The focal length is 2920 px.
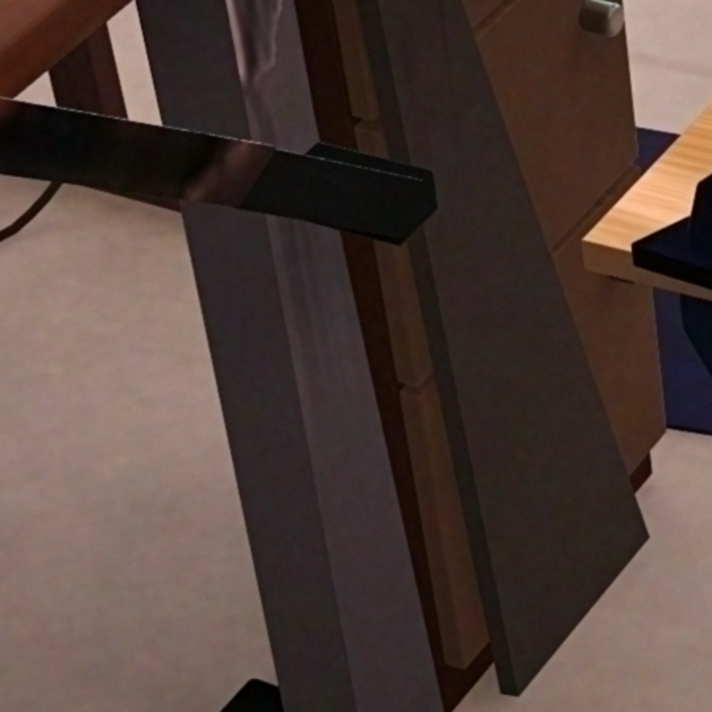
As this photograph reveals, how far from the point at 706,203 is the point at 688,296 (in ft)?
0.15

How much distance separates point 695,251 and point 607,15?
755mm

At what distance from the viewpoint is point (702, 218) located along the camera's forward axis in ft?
3.10

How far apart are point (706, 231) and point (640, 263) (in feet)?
0.09

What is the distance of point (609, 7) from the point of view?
169.2 centimetres

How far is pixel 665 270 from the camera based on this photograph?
3.145 feet

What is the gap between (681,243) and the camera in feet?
3.15

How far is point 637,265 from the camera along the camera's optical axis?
0.97 m

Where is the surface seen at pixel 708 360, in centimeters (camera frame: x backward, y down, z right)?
(-98.3, 0.2, 11.9)

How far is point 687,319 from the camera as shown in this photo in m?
0.98

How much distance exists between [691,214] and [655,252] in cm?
1.8

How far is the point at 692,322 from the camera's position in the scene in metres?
0.98

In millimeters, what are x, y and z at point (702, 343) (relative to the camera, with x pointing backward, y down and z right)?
(-981, -4, 117)

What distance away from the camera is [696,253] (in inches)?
37.51

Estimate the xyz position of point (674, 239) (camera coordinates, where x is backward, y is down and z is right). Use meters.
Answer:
(-0.961, -0.038, 0.105)

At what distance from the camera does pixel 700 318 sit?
0.97 meters
